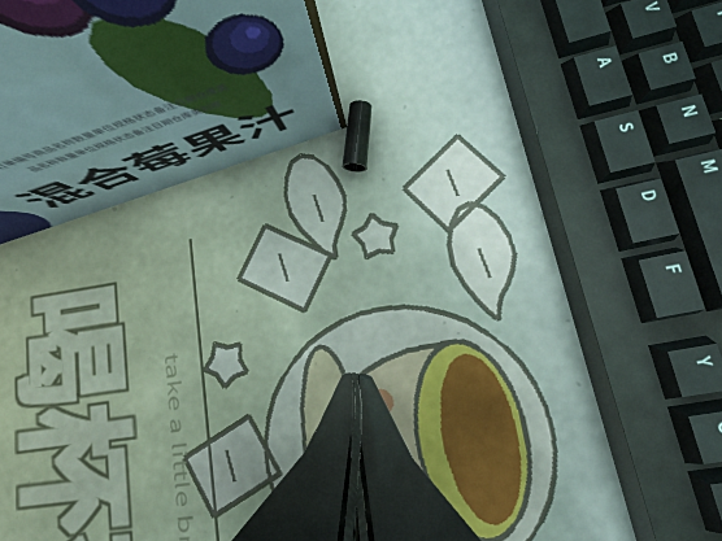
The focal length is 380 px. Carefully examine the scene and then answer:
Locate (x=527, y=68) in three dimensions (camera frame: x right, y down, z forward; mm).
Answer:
(60, -73, 138)

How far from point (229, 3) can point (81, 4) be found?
2.9cm

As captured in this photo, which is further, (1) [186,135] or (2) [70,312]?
(2) [70,312]

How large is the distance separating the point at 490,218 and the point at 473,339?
1.81 inches

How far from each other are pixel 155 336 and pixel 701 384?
0.617 ft

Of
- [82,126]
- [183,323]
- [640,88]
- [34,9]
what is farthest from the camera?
[183,323]

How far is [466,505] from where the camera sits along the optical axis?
140 millimetres

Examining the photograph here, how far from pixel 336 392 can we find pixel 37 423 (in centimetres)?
15.1

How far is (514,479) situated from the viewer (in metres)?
0.139

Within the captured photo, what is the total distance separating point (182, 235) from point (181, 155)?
35 millimetres

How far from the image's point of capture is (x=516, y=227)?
0.147 m

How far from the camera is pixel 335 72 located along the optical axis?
158 mm

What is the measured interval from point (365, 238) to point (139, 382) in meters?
0.108

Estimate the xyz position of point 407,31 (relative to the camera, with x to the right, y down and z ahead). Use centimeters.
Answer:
(1.9, -10.0, 15.7)

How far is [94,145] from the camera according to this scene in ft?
0.382

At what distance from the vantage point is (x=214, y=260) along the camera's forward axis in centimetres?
15.5

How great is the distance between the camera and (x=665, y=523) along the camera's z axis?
12.2cm

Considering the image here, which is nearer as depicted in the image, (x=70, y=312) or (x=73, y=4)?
(x=73, y=4)

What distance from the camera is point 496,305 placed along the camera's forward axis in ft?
0.475

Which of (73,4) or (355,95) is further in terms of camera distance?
(355,95)

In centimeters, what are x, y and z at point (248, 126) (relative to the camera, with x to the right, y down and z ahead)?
(-4.0, -5.1, 13.2)

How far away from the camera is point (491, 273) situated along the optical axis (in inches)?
5.75

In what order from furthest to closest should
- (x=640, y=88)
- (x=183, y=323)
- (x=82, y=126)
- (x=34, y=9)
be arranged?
(x=183, y=323), (x=640, y=88), (x=82, y=126), (x=34, y=9)
